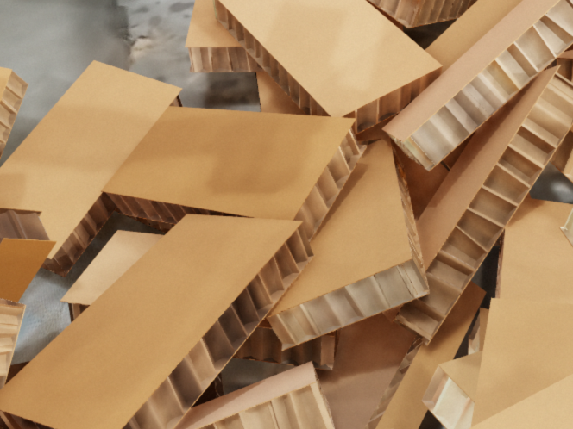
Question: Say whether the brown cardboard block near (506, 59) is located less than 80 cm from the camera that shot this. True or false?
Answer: True

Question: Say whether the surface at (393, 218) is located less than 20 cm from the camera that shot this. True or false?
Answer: False

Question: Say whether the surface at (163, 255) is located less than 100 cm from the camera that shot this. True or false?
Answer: True

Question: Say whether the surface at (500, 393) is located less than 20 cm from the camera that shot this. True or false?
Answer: False

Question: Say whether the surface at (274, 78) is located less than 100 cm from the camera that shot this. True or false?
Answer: True

